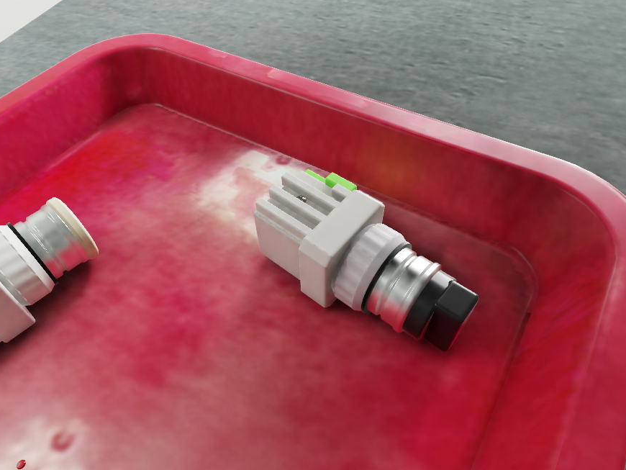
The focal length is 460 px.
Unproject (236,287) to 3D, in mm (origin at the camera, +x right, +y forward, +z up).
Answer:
(-27, 164, -19)

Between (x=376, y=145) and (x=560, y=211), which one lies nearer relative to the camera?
(x=560, y=211)

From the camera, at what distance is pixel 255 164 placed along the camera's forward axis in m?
0.204

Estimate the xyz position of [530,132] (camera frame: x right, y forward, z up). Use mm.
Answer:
(100, 218, 48)

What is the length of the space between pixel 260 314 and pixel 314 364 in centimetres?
2.6

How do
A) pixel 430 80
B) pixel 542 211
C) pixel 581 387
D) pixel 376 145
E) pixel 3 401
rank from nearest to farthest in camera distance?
1. pixel 581 387
2. pixel 3 401
3. pixel 542 211
4. pixel 376 145
5. pixel 430 80

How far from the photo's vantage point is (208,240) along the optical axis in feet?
0.583

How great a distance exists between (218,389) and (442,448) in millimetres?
67

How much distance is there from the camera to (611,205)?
15.0cm

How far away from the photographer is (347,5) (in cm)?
30.2

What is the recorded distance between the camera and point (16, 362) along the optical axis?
148 millimetres

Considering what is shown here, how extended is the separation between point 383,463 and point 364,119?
12.1cm

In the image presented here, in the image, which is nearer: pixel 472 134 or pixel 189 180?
pixel 472 134

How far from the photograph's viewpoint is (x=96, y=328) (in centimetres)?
15.5

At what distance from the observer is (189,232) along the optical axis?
0.180 m

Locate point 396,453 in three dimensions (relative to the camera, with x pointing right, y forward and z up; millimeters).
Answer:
(23, 129, -60)

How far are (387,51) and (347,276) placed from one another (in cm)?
17.6

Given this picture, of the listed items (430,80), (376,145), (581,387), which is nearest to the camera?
(581,387)

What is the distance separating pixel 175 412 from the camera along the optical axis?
137mm

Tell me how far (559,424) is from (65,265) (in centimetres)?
15.3

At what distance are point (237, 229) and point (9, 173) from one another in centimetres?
10.7

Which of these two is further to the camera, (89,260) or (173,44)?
(173,44)

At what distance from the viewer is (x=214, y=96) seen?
0.703 feet
